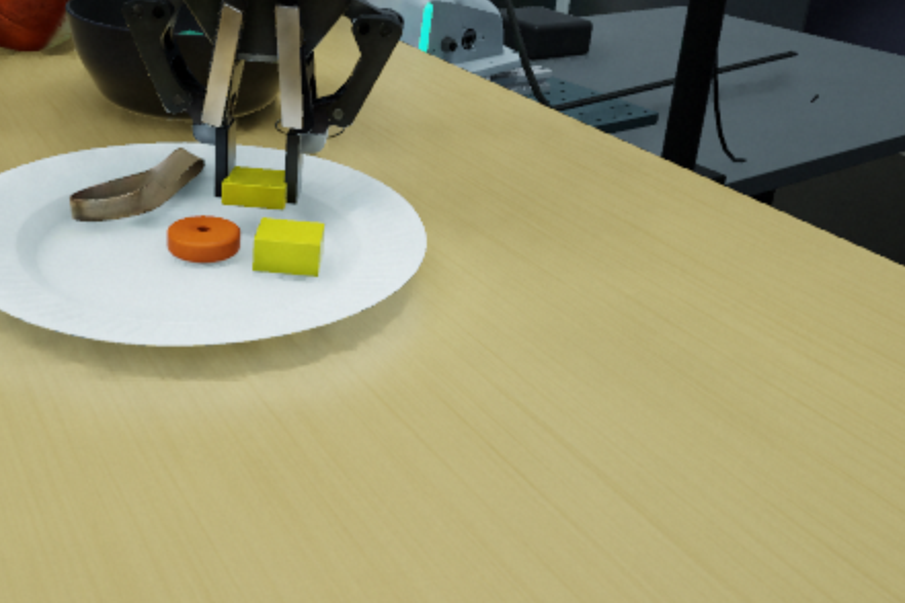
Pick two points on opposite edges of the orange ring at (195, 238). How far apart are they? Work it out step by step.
Actual span ≈ 3.5 cm
Edges: (166, 238), (239, 238)
Apparent span = 239 - 166 = 73 px
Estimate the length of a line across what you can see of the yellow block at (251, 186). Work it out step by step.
Actual span ≈ 3.3 cm
Edges: (222, 184), (286, 190)
Apparent span = √((286 - 222)² + (190 - 184)²) = 64 px
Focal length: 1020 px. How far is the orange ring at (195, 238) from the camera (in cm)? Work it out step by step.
Depth = focal length · actual span / apparent span = 1020 · 3.5 / 73 = 48.9 cm
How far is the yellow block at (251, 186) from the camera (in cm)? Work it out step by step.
Depth = focal length · actual span / apparent span = 1020 · 3.3 / 64 = 52.6 cm
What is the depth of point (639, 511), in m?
0.341
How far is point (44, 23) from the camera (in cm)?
82.8
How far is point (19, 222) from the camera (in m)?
0.496
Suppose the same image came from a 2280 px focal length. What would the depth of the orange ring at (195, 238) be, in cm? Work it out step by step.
Depth = focal length · actual span / apparent span = 2280 · 3.5 / 73 = 109.3 cm
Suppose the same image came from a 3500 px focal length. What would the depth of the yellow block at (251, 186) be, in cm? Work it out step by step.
Depth = focal length · actual span / apparent span = 3500 · 3.3 / 64 = 180.5 cm
